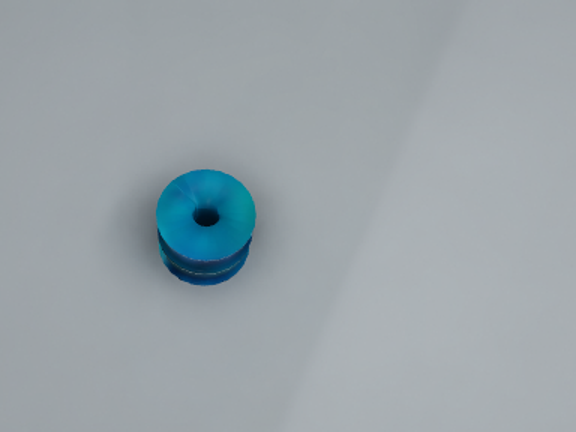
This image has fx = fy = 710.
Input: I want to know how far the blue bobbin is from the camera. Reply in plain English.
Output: 0.144 metres.
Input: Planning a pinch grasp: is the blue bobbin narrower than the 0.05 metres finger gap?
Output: yes
